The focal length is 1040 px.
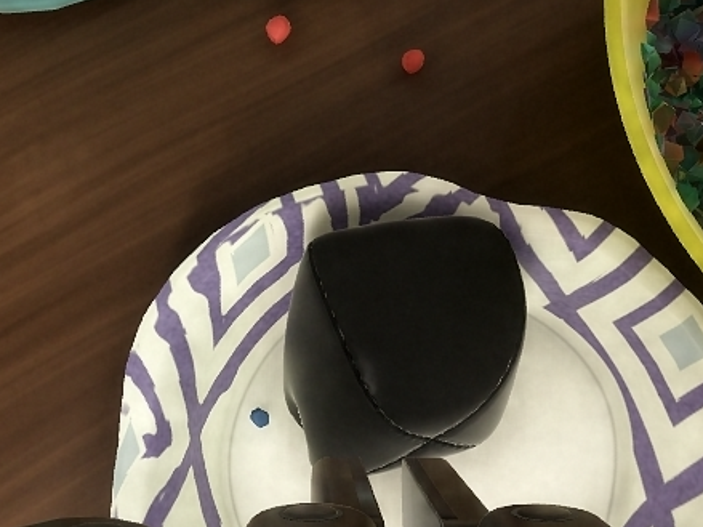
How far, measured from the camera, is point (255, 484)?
0.867 ft

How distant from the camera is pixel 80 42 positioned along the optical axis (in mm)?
276

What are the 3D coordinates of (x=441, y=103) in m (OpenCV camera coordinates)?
(0.024, -0.043, 0.278)

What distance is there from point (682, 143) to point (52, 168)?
15.9 cm

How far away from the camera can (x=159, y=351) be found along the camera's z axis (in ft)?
0.773

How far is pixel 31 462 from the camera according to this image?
0.865 feet

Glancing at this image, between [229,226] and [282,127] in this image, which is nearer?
[229,226]

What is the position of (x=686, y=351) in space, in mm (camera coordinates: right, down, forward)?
(76, 20, 240)

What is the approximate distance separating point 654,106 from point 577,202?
0.038 meters

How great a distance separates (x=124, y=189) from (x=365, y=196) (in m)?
0.070

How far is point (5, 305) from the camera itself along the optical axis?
267mm

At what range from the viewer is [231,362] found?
0.850 ft

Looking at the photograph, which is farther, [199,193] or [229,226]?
[199,193]

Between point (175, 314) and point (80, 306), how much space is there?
43mm

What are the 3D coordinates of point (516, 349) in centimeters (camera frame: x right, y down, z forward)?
(3.6, 1.9, 22.8)

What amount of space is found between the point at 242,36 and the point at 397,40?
0.137 ft

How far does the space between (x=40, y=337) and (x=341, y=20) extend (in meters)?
0.116

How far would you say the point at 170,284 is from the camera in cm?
23.9

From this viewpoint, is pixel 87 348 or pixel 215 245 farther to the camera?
pixel 87 348

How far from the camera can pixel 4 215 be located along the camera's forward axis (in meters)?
0.270

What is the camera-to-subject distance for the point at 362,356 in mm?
215
